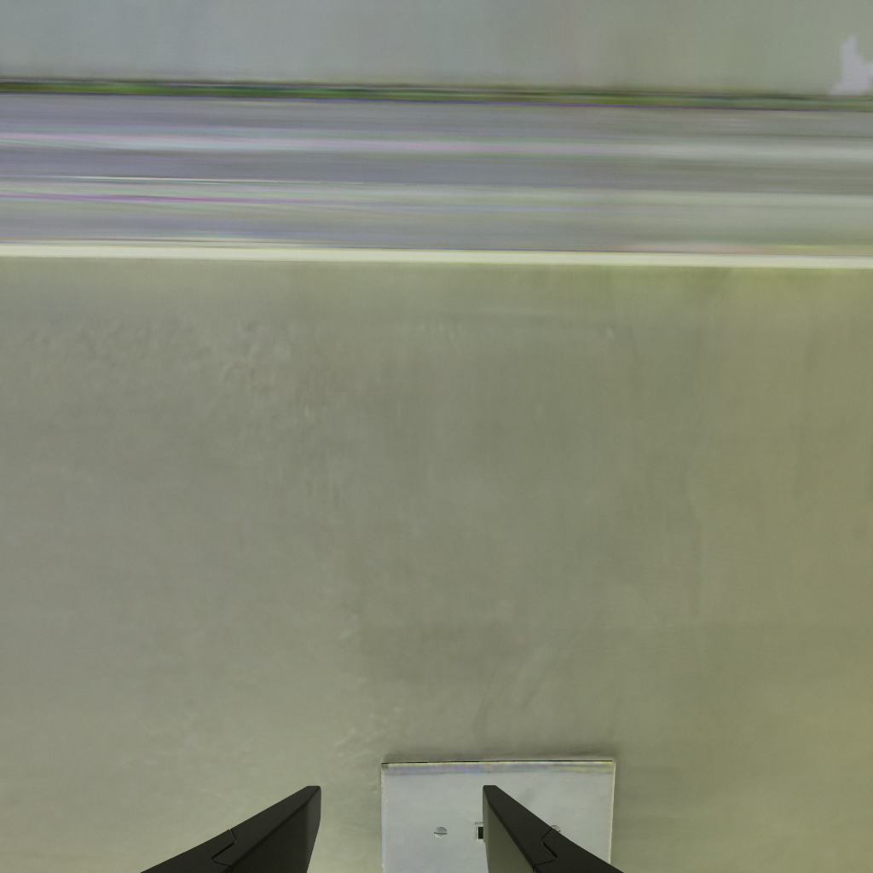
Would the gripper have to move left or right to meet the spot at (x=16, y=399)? left
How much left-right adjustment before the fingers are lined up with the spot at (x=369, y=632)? left by 0.9 inches
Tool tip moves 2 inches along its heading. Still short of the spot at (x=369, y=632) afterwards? yep
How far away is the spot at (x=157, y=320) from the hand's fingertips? 8.5 inches
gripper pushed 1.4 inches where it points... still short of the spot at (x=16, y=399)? yep
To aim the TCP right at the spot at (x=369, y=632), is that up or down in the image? up
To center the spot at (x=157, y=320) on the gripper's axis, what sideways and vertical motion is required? left by 4.7 inches; up by 6.5 inches
